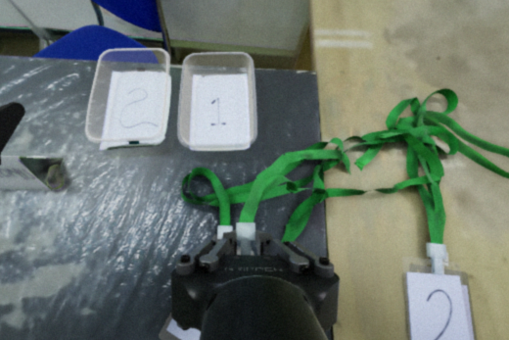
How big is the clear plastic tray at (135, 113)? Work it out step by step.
True span ≈ 16.9 cm
Edges: (128, 48), (128, 147)
Apparent span = 147 - 48 = 99 px
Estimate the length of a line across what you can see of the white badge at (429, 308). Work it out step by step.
True span ≈ 7.9 cm
Edges: (407, 312), (466, 303)
Apparent span = sqrt((466 - 407)^2 + (312 - 303)^2) = 60 px
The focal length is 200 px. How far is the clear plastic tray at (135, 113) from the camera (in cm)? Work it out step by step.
Distance = focal length * true span / apparent span = 200 * 16.9 / 99 = 34.1 cm
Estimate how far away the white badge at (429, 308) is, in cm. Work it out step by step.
Distance = focal length * true span / apparent span = 200 * 7.9 / 60 = 26.3 cm
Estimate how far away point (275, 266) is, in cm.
12.3
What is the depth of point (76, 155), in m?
0.327
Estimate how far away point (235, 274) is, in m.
0.112
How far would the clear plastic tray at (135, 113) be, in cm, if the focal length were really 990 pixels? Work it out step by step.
Distance = focal length * true span / apparent span = 990 * 16.9 / 99 = 169.0 cm
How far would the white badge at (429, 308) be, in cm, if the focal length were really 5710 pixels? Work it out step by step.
Distance = focal length * true span / apparent span = 5710 * 7.9 / 60 = 751.8 cm
